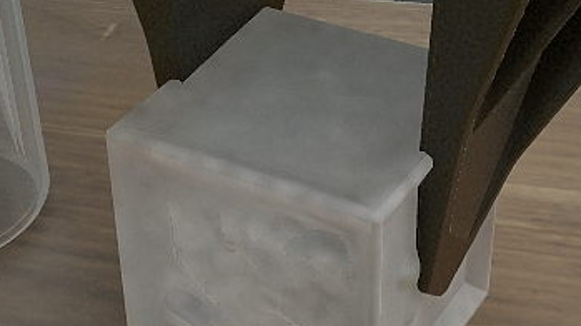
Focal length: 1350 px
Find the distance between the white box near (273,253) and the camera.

Approx. 222 mm

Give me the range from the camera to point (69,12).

Approx. 465 mm

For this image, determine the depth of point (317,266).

Approx. 218 mm

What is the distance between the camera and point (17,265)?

Approx. 332 mm

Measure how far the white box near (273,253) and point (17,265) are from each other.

Approx. 128 mm

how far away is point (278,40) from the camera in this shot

Approx. 258 mm

